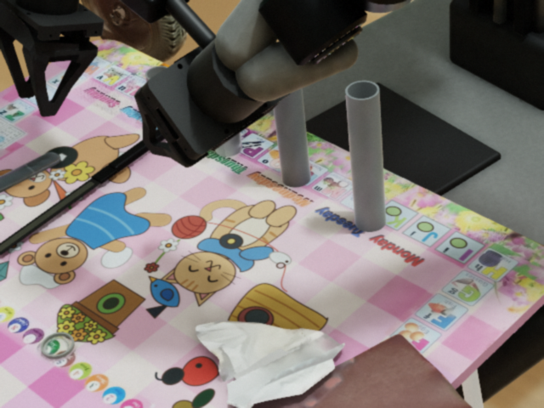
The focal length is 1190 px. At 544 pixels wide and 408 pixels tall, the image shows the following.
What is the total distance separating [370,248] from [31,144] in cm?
37.8

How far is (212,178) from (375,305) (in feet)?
0.755

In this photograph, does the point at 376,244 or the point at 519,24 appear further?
the point at 519,24

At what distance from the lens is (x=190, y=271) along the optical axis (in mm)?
1017

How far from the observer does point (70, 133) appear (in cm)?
119.2

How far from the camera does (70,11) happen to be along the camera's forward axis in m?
1.063

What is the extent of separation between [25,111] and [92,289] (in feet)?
0.966

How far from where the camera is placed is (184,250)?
40.90 inches

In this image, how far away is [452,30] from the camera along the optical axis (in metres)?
1.395

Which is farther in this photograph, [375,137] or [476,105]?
[476,105]

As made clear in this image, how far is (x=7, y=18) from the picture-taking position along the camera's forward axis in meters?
1.071

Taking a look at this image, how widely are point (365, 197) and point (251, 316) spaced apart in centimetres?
14.3

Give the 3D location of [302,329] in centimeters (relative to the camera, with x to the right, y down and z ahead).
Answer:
(2.4, 9.9, 94.4)

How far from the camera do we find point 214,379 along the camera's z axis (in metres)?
0.919

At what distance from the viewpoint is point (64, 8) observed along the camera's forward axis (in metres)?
1.057

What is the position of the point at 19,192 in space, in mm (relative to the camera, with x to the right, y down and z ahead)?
(-239, -11, 1126)

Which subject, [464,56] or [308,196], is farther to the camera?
[464,56]
